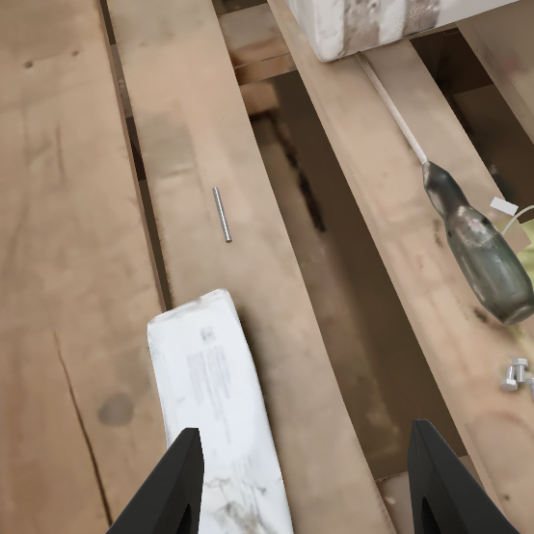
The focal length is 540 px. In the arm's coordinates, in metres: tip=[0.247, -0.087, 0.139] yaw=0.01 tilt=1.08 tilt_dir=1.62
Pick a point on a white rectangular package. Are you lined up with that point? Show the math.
White rectangular package: pixel (209, 345)
Spot straight below the gripper: (328, 503)
Error right in the picture: about -0.067 m
Error up in the picture: about 0.085 m
Picture right, in the arm's axes = (cos(yaw), sin(yaw)) = (cos(0.01), sin(0.01)) = (1.000, 0.010)
Picture up, in the arm's axes = (-sin(yaw), cos(yaw)) = (-0.010, 1.000)
Move = error right * picture right + error up * picture up = -0.067 * (1.000, 0.010) + 0.085 * (-0.010, 1.000) = (-0.068, 0.084) m
Target = tip + move = (0.247, -0.087) + (-0.068, 0.084) = (0.179, -0.003) m
Distance to move = sqrt((-0.068)^2 + 0.084^2) = 0.108 m
Lined up (within 0.02 m)? 0.108 >= 0.02, so no
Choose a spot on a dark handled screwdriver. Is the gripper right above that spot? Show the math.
Dark handled screwdriver: pixel (490, 286)
Spot straight below the gripper: (328, 503)
Error right in the picture: about 0.100 m
Error up in the picture: about 0.116 m
Picture right, in the arm's axes = (cos(yaw), sin(yaw)) = (cos(0.01), sin(0.01)) = (1.000, 0.010)
Picture up, in the arm's axes = (-sin(yaw), cos(yaw)) = (-0.010, 1.000)
Move = error right * picture right + error up * picture up = 0.100 * (1.000, 0.010) + 0.116 * (-0.010, 1.000) = (0.099, 0.117) m
Target = tip + move = (0.247, -0.087) + (0.099, 0.117) = (0.346, 0.030) m
Distance to move = sqrt(0.099^2 + 0.117^2) = 0.153 m
Lined up (within 0.02 m)? 0.153 >= 0.02, so no
